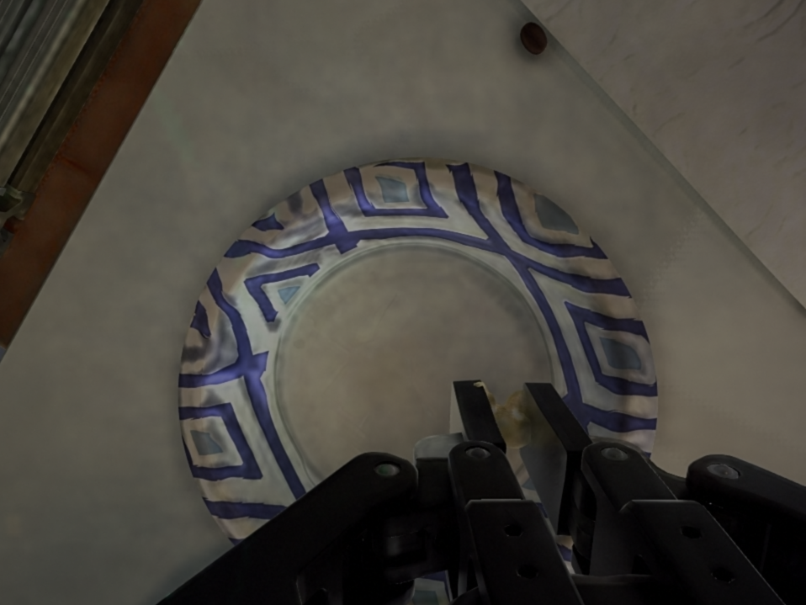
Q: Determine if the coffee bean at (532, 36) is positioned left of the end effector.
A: No.
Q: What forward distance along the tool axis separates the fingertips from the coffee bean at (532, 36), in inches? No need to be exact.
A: Around 3 inches.
